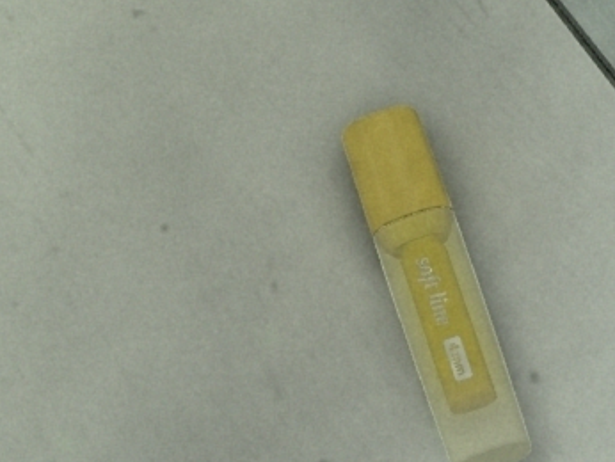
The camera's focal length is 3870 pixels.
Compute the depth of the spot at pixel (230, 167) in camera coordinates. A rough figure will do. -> 117 centimetres
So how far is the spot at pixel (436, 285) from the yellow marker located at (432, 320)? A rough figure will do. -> 1 centimetre
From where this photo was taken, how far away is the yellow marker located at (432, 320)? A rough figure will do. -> 111 centimetres
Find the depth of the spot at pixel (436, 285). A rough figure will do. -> 111 centimetres
